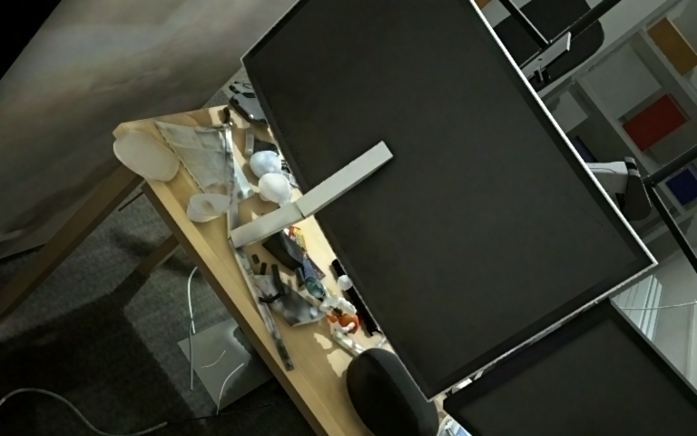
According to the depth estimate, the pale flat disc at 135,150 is 1.23 m from the camera.
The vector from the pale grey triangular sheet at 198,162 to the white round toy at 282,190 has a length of 0.15 m.
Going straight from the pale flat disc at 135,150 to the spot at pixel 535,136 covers 0.61 m.
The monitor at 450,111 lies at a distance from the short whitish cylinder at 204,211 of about 0.40 m.
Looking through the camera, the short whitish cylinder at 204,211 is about 1.21 m away.
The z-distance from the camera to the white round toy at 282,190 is 1.39 m.
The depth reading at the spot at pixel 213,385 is 2.14 m.
